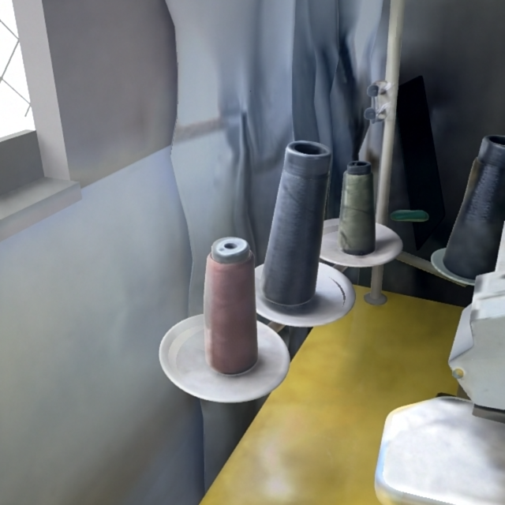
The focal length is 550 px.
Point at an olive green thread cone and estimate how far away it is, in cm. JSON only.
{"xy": [356, 185], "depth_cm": 65.6}
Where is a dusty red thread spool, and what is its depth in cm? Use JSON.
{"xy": [231, 306], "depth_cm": 48.1}
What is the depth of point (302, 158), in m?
0.52
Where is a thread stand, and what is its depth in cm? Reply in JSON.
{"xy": [327, 306], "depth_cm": 61.0}
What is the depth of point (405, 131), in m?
1.12
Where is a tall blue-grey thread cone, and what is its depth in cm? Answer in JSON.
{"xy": [301, 260], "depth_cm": 56.9}
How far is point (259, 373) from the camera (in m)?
0.52
